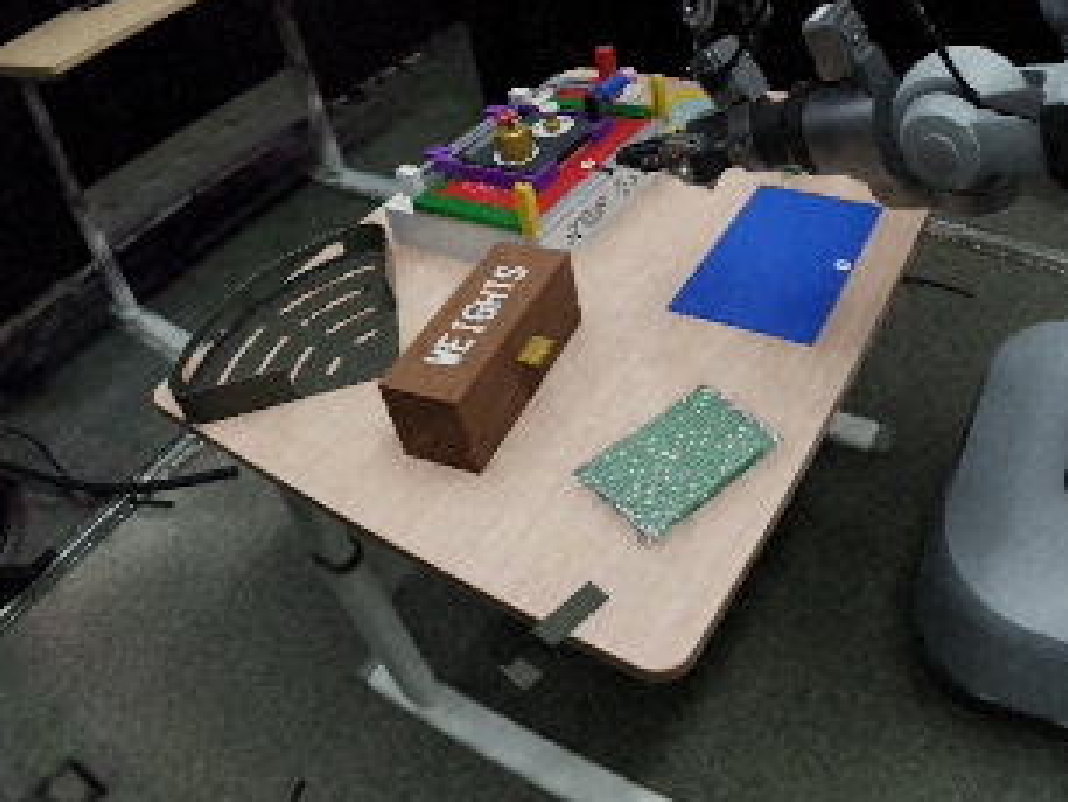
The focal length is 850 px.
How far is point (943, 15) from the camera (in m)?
1.662
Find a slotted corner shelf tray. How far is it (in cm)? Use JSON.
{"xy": [264, 393], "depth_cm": 74.1}
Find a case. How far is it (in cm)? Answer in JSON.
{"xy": [467, 404], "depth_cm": 61.3}
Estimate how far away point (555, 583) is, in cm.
55.9
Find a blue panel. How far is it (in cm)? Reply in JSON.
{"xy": [768, 253], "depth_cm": 80.5}
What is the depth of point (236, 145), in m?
2.119
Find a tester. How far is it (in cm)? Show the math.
Location: (432, 225)
Endpoints: (432, 251), (665, 86)
Apparent span = sqrt((665 - 432)^2 + (251 - 86)^2) = 286 px
Real span ≈ 32.2 cm
Depth = focal length * real span / apparent span = 850 * 32.2 / 286 = 95.7 cm
